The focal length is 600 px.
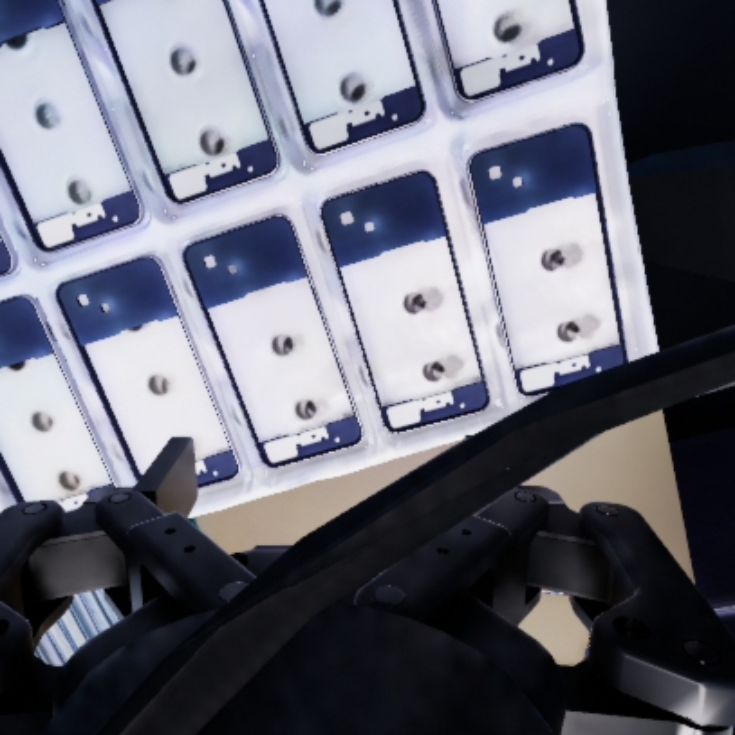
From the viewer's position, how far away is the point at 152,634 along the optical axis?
7.2cm

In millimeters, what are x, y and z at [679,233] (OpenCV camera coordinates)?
(397, -171, 774)

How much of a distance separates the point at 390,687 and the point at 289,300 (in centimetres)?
34.5

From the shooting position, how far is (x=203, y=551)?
116 millimetres

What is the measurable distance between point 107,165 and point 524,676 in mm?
374

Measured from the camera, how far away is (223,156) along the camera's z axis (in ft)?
1.20

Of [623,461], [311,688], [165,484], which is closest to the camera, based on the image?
[311,688]

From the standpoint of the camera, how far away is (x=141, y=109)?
0.36m

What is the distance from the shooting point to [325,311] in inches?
15.60

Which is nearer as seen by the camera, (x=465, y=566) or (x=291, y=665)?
(x=291, y=665)

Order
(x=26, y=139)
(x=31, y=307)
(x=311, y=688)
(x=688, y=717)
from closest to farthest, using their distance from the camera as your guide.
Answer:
(x=311, y=688) < (x=688, y=717) < (x=26, y=139) < (x=31, y=307)

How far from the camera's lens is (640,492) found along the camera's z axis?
46.2 centimetres

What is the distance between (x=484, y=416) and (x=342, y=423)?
98 millimetres

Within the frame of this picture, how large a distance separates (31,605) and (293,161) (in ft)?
0.94

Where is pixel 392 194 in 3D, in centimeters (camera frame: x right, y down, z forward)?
(1.5, -10.7, 36.8)

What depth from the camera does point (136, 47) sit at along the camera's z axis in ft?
1.15

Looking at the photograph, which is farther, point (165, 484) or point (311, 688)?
point (165, 484)

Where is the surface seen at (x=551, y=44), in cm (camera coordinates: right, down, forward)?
(10.5, -18.5, 34.3)

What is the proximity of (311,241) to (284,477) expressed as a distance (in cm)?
16.4

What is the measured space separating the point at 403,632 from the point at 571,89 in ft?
1.17

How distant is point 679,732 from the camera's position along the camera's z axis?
96mm

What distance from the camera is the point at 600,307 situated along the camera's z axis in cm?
39.7
